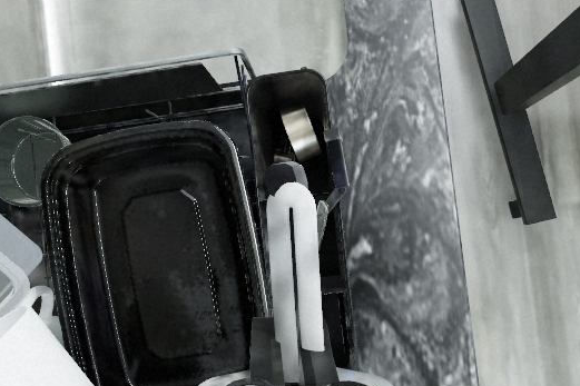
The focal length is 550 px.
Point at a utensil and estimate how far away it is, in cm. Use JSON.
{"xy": [296, 210], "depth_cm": 12.8}
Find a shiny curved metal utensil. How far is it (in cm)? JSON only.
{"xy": [294, 122], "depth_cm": 43.9}
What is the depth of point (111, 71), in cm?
41.2
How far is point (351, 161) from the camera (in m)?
0.557
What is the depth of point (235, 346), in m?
0.446
